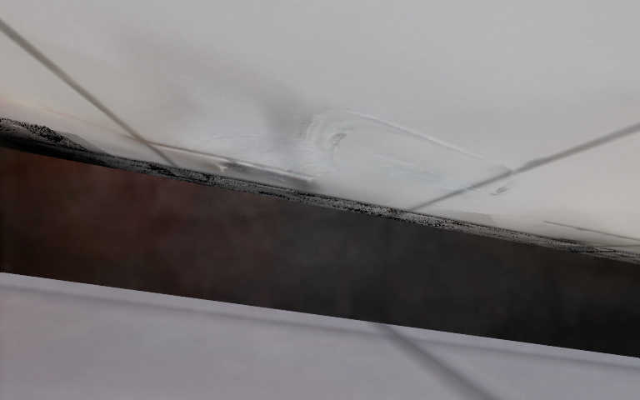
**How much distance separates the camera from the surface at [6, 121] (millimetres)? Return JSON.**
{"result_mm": 148}

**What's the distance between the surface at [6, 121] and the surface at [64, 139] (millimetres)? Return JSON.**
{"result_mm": 26}

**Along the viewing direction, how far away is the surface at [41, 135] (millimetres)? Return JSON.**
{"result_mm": 164}

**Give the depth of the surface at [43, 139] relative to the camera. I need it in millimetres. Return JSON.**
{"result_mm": 172}

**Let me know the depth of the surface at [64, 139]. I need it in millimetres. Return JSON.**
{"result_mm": 165}

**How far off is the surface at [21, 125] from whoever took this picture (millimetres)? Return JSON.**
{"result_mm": 151}

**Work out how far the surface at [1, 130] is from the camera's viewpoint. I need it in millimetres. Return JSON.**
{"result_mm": 166}

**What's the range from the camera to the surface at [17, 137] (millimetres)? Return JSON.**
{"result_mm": 175}

